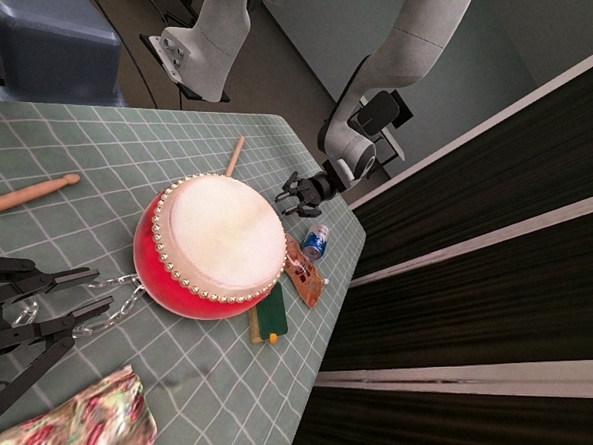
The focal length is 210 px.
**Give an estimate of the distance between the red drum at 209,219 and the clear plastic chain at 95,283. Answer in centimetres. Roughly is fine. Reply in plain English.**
About 17 cm, straight-line.

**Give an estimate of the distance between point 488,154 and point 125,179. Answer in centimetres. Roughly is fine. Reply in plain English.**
About 125 cm, straight-line.

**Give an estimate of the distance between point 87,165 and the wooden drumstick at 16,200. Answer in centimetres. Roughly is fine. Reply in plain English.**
About 11 cm, straight-line.

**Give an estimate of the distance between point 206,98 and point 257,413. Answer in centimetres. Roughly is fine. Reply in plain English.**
About 78 cm, straight-line.

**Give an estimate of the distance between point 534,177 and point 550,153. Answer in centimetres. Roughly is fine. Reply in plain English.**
About 9 cm, straight-line.

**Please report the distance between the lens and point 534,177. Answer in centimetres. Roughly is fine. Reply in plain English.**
About 76 cm from the camera.

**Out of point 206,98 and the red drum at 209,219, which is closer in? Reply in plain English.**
That's the red drum at 209,219.

